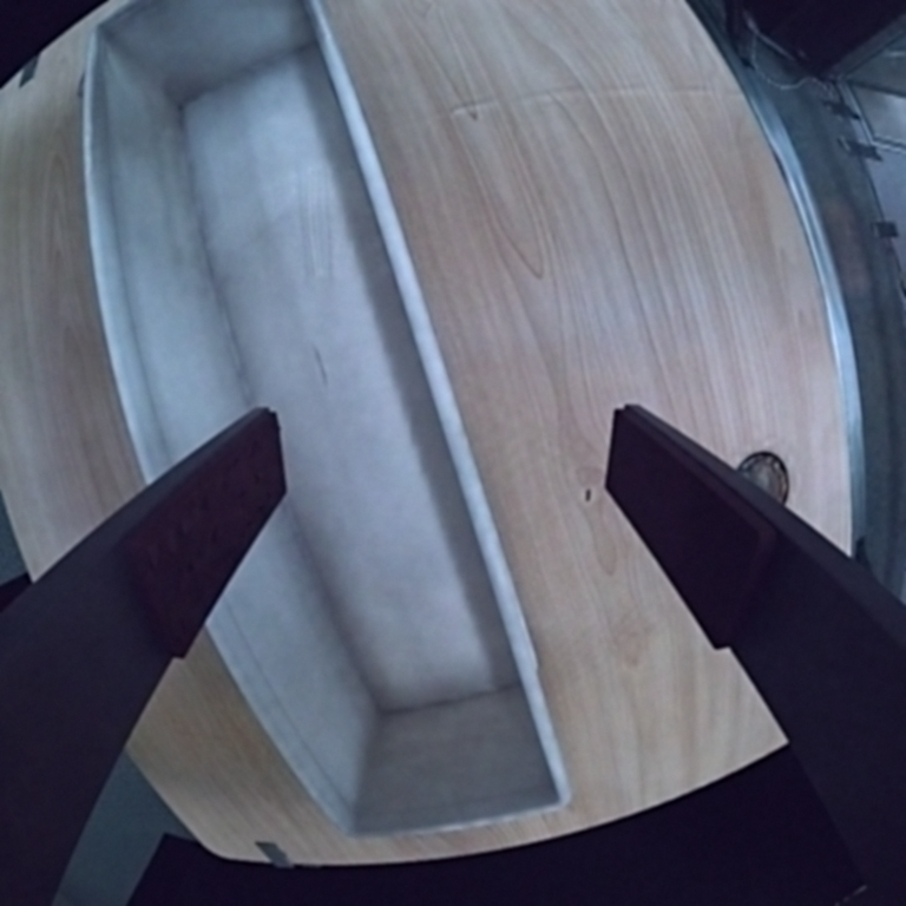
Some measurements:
Operator question: is the spot at pixel x=399, y=769 to the gripper's left in this view? (Y/N)
Answer:
Y
Measure the gap from the fingertips to the spot at pixel x=72, y=374.
Answer:
27.9 centimetres
How far does the arm still need to advance before the fingertips are even with the spot at pixel x=399, y=769?
Answer:
2.9 centimetres
How far do the arm's fingertips sit from the spot at pixel x=205, y=706?
Answer:
29.3 centimetres
Looking through the gripper camera, what's the vertical distance between the gripper's aim line and the spot at pixel x=399, y=769?
Answer:
down: 18.2 centimetres
